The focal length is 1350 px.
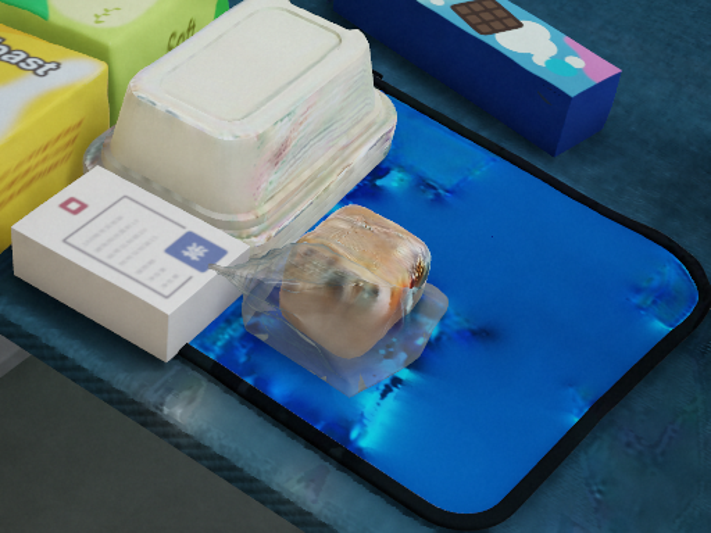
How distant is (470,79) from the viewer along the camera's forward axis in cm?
90.8

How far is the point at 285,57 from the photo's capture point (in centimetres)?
79.1

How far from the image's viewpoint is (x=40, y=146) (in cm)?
74.6

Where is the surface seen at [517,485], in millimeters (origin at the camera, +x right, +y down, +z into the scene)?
(80, 108, 669)

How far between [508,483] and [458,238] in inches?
7.23

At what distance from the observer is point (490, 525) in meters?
0.65

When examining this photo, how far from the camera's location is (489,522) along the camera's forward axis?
2.130 feet

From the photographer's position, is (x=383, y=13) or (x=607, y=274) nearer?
(x=607, y=274)

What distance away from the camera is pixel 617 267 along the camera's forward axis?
2.636 ft

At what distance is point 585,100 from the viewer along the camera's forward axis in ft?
2.85

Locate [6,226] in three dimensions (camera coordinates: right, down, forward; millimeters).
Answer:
(-191, -22, 742)

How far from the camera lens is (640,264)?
2.651 ft

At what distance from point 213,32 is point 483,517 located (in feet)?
1.08

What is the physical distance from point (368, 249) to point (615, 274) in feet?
0.59

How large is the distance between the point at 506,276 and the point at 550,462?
0.457 ft

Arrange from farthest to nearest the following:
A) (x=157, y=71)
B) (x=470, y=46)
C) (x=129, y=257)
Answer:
(x=470, y=46), (x=157, y=71), (x=129, y=257)

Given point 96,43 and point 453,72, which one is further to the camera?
point 453,72
